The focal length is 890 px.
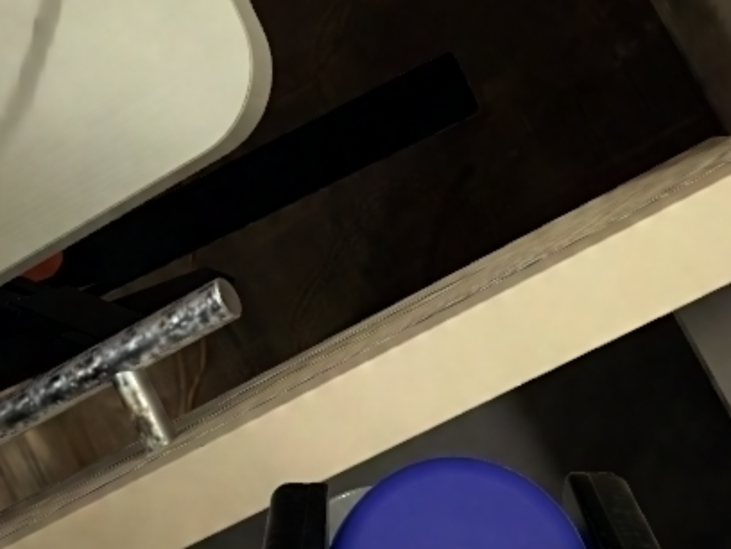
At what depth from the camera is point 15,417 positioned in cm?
25.0

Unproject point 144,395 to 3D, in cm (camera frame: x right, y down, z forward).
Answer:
(-5.9, 3.2, 24.4)

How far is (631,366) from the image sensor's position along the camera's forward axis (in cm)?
26.3

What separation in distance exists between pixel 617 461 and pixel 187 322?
0.430 feet

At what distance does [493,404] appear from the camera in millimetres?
273

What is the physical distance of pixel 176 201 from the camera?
96.7cm

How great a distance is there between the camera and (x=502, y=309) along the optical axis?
0.177 meters

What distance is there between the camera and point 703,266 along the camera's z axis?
0.552 feet

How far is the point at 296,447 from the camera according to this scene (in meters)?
0.191

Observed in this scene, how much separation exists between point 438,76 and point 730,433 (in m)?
0.676

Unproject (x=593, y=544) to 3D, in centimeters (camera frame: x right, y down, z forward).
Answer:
(2.4, 2.8, 9.7)

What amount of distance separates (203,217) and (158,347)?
2.424 ft

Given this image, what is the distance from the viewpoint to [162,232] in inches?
38.41

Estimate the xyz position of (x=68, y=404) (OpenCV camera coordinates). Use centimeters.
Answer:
(-8.1, 3.5, 24.9)

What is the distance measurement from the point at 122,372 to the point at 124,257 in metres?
0.774

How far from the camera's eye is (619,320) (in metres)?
0.173
